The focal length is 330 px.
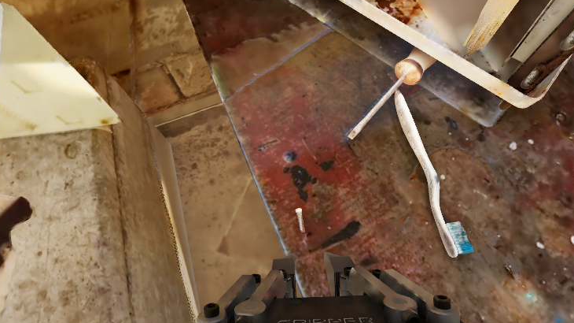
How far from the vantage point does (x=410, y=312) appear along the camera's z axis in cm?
10.6

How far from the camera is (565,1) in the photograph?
0.255 m

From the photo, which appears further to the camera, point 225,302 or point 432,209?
point 432,209

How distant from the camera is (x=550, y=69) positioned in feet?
0.954

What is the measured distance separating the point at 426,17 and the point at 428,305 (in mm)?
337

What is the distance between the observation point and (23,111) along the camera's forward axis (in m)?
0.546

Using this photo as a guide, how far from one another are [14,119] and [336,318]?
2.224 ft

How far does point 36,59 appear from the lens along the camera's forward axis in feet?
1.463

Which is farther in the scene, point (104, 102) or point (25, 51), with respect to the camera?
point (104, 102)

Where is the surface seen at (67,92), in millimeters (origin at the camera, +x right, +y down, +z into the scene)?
(-354, -111, 520)

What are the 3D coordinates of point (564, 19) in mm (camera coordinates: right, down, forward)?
(221, -113, 262)

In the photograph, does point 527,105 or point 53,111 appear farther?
point 53,111

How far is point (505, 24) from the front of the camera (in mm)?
352

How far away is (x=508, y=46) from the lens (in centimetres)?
34.2

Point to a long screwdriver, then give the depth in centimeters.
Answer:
(410, 76), 35.8 centimeters

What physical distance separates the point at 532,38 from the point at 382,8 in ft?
0.478

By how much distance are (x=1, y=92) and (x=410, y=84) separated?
1.941 feet

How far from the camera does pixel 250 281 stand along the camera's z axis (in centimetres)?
13.9
